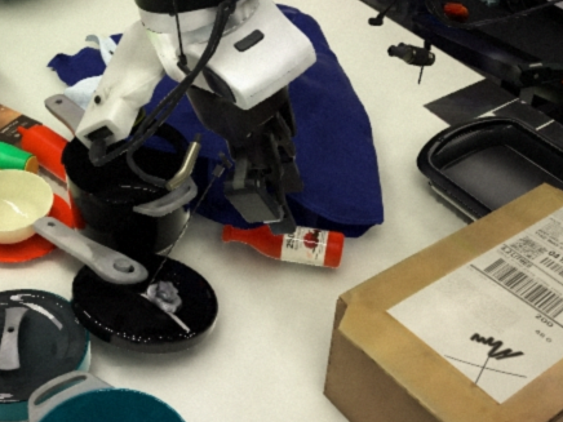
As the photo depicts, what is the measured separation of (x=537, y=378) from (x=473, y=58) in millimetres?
696

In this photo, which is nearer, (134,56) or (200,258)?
(134,56)

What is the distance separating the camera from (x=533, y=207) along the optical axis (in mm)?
720

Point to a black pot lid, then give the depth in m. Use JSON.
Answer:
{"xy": [100, 291], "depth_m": 0.712}

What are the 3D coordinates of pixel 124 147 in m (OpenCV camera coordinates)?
(-0.105, -0.042, 0.583)

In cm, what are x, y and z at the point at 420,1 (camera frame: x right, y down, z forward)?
(19.0, -28.6, 120.1)

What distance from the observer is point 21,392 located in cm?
64.2

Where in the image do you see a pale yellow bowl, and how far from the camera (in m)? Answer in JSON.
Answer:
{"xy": [8, 216], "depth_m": 0.819}

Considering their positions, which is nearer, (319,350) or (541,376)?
(541,376)

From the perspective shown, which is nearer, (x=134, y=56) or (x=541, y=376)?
(x=541, y=376)

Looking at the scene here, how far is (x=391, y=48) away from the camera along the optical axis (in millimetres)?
778

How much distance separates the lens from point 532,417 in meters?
0.553

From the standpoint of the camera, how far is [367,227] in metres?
0.833

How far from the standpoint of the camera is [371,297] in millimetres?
631

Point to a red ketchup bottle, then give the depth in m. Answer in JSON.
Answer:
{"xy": [314, 240], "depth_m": 0.786}

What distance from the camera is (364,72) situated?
1.047m

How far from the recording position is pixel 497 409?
55.7cm

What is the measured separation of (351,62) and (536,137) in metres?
0.248

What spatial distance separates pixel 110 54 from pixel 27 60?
0.103 m

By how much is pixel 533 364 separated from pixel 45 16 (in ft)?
2.521
